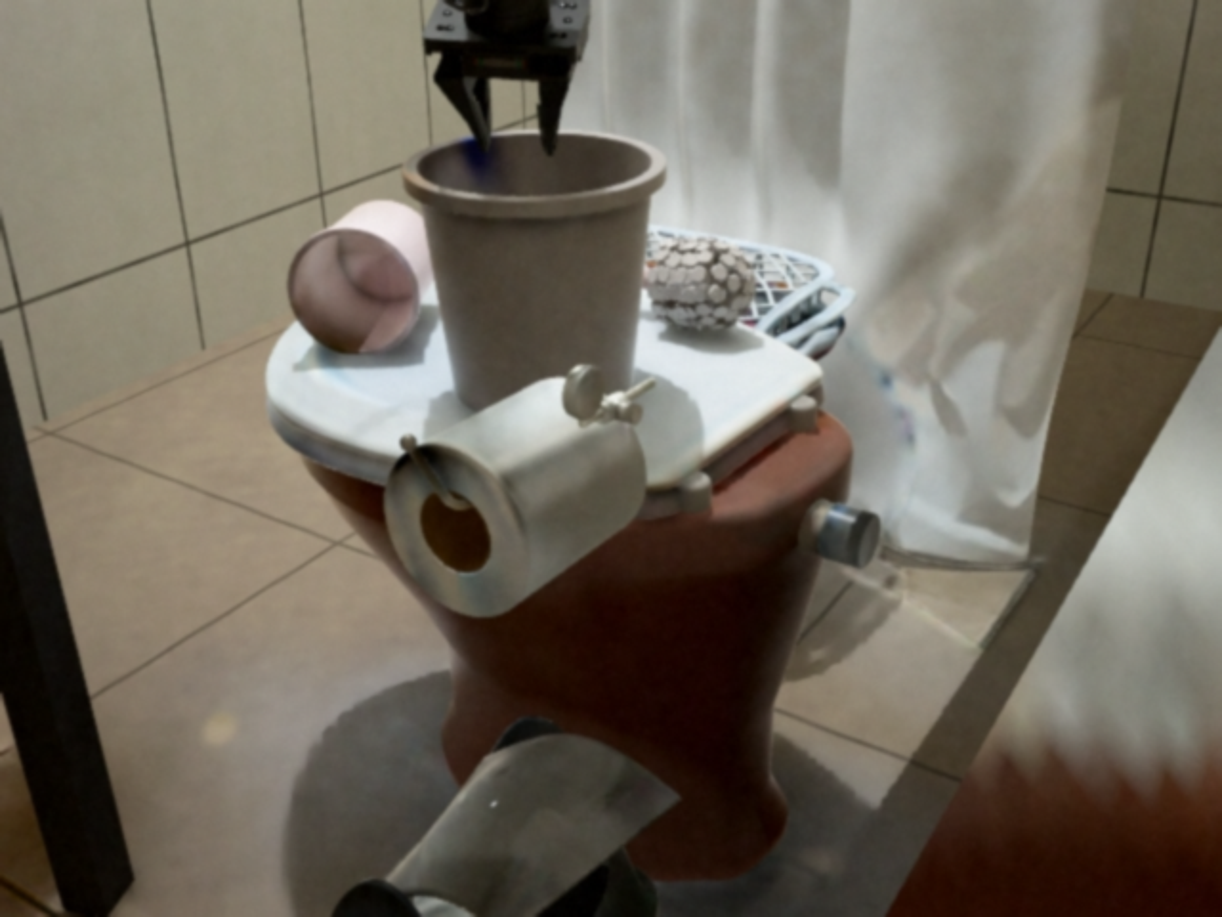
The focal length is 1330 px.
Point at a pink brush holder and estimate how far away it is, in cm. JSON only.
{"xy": [373, 295], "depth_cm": 116.6}
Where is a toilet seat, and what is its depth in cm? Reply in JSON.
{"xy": [354, 461], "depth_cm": 96.9}
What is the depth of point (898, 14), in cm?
145.6
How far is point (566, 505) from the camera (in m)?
0.642
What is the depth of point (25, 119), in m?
1.791
